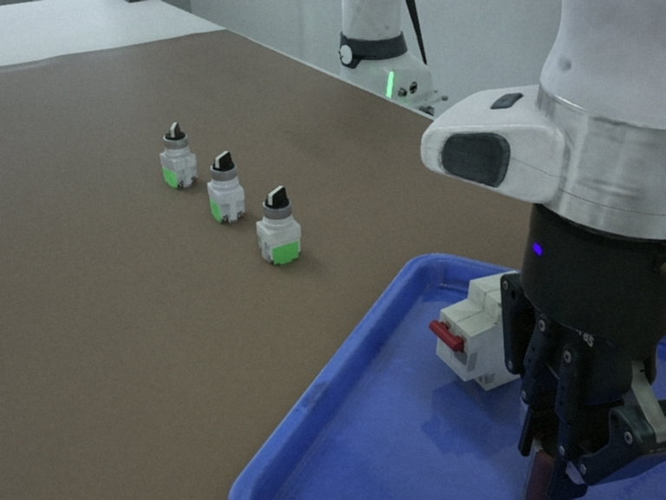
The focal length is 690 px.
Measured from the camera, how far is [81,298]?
0.624m

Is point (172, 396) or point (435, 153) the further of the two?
point (172, 396)

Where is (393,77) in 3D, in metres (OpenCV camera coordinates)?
(0.113, -0.322, 1.293)

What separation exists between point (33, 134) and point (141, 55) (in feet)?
1.354

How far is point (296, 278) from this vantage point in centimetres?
65.0

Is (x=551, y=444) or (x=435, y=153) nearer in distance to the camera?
(x=435, y=153)

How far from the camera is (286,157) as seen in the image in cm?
89.7

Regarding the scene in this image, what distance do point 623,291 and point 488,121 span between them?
0.296ft

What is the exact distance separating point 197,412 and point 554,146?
33.2cm

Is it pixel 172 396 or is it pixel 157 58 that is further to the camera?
pixel 157 58

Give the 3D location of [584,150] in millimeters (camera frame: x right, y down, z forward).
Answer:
(96, -38, 263)

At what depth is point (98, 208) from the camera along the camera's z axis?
777 millimetres

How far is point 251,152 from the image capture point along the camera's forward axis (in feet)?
2.996

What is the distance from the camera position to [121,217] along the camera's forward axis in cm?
75.8

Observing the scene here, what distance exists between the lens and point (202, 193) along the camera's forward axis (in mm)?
809

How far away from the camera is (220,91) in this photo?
1.134 meters

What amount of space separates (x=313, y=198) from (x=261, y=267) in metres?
0.156
